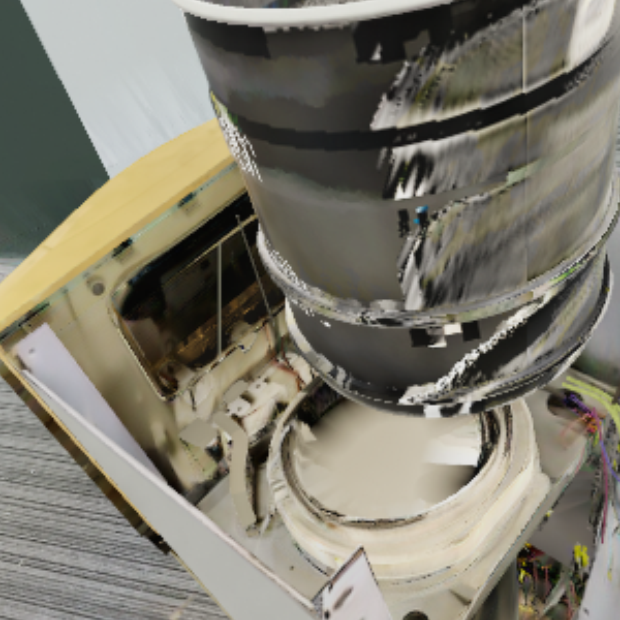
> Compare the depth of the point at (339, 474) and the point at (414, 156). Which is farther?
point at (339, 474)
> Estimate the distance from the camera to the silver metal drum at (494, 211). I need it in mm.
213
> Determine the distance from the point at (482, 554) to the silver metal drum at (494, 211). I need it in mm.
316
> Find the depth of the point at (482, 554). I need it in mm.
445
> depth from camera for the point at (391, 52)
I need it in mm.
181
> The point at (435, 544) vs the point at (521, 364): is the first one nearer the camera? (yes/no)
no
